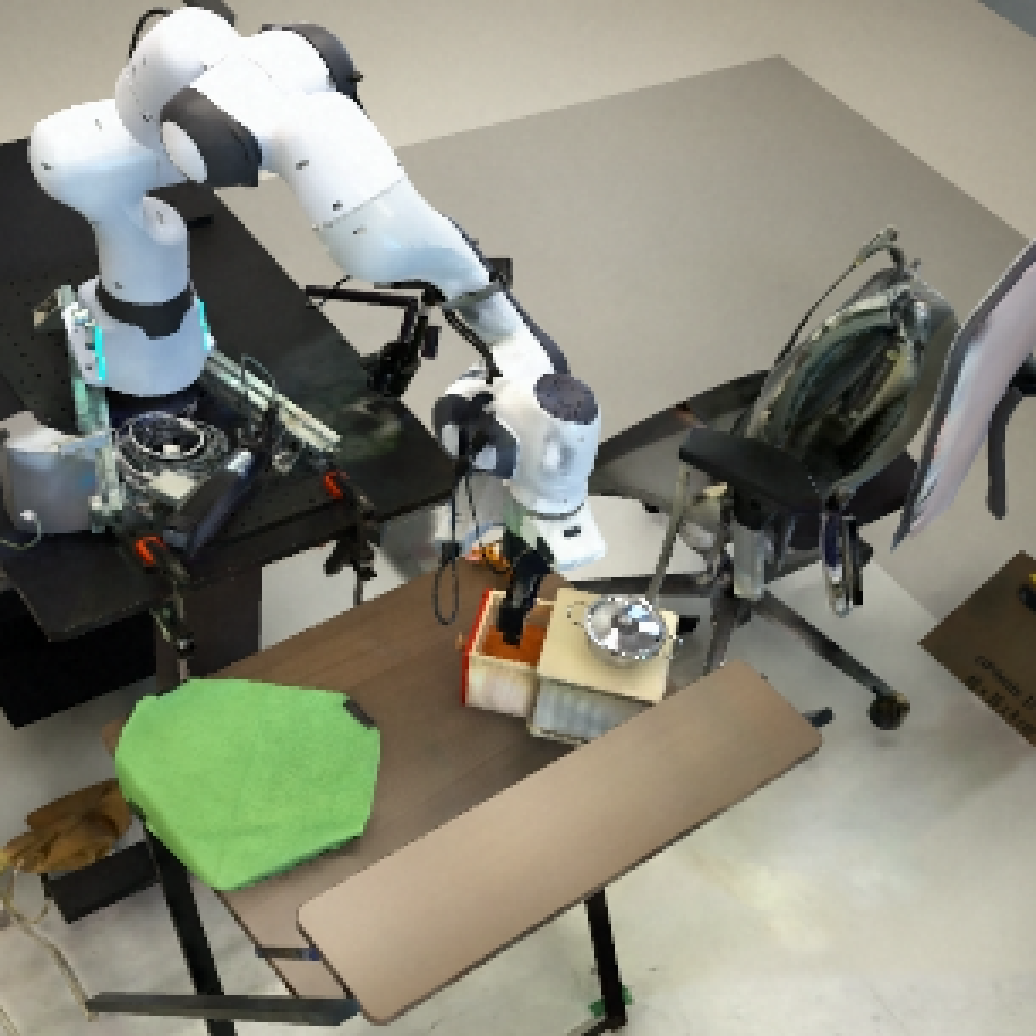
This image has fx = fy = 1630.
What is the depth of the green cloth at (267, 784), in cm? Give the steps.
Actual size ≈ 28.4 cm
Edges: (119, 784), (372, 784)
Size in the image = 372 - 119 = 253 px
Distance from the camera = focal length · actual size / size in the image = 1630 · 28.4 / 253 = 183.0 cm
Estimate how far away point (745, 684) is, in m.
1.896
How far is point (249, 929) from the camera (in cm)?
173.1
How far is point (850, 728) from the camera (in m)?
3.013
